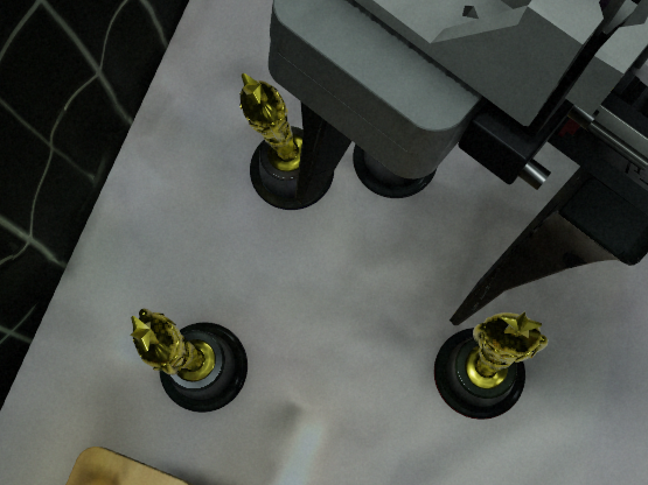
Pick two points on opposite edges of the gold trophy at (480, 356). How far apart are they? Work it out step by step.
Actual size: about 4.7 cm
Edge pixels: (448, 339), (525, 379)
Apparent size = sqrt((525 - 448)^2 + (379 - 339)^2) = 87 px
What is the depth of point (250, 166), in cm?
61.0
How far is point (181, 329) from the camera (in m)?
0.585
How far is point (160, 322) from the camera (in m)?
0.467
